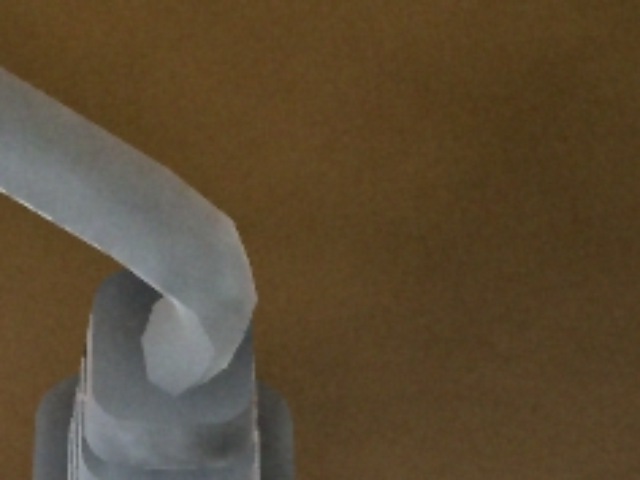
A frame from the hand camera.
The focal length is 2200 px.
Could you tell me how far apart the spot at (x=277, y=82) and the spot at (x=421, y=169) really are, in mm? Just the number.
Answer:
12
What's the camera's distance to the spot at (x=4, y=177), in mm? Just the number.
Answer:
89
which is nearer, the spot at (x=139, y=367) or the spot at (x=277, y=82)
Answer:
spot at (x=139, y=367)
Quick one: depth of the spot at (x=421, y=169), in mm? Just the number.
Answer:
131
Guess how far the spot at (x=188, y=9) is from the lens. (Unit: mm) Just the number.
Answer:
117
